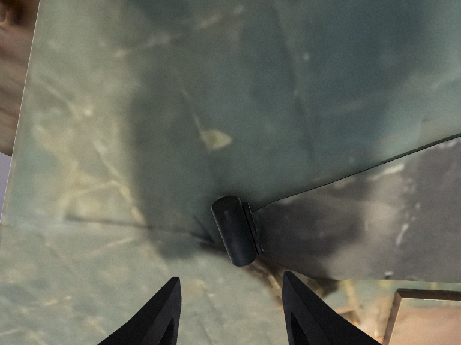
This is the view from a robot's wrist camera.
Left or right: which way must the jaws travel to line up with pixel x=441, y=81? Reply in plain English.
For pixel x=441, y=81, it's right.
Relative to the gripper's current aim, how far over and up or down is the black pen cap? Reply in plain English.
0.006 metres right and 0.006 metres up, then it's aligned.
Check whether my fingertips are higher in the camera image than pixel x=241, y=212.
No.
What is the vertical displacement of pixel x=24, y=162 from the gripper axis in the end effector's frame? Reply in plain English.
Go 0.045 metres up.
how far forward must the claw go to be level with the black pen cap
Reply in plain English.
About 0.017 metres, forward only.
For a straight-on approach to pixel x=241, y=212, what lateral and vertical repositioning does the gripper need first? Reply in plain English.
Shift 0.005 metres right and 0.024 metres up.
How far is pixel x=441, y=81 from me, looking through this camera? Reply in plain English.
0.108 metres or so.
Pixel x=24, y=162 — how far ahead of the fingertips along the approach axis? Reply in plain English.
Pixel x=24, y=162: 0.030 metres.
